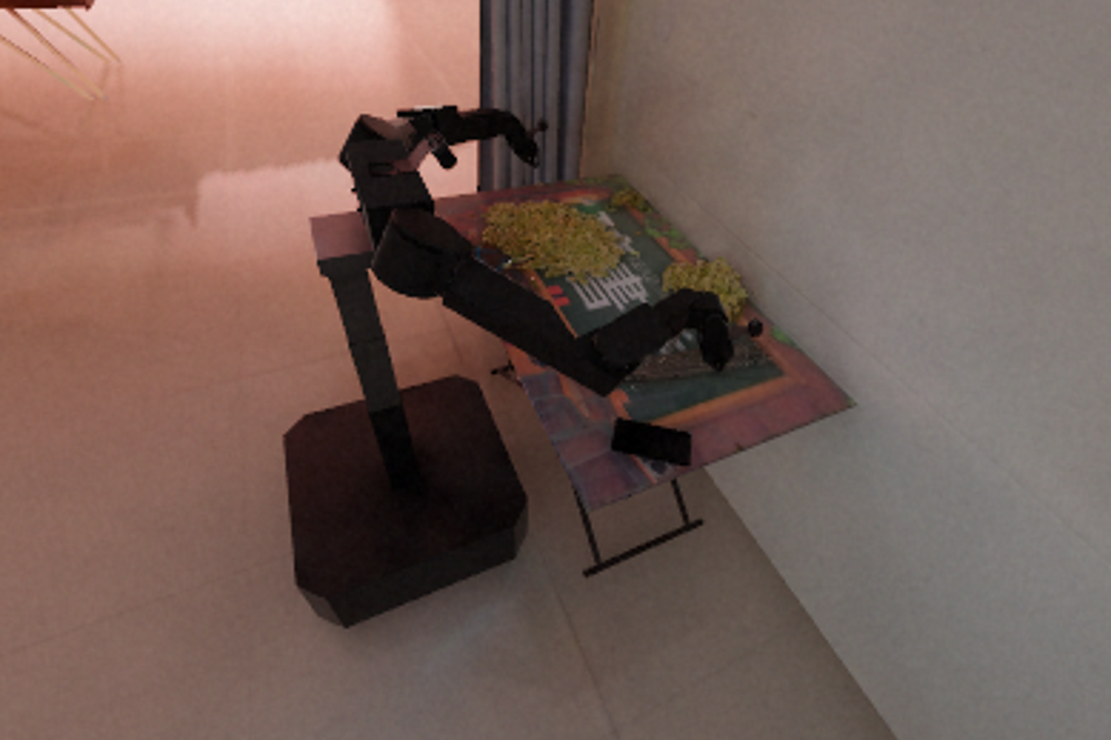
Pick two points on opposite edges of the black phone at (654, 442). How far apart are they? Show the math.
True span ≈ 16.2 cm
Endpoints: (612, 434), (690, 449)
Span in pixels = √((690 − 612)² + (449 − 434)²) = 79 px
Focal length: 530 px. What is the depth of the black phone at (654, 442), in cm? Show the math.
Depth = focal length × true span / span in pixels = 530 × 16.2 / 79 = 108.7 cm
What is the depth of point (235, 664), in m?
1.379
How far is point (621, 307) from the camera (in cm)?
141.4
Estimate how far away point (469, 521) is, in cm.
145.6
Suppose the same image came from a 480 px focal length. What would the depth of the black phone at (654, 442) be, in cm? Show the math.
Depth = focal length × true span / span in pixels = 480 × 16.2 / 79 = 98.4 cm
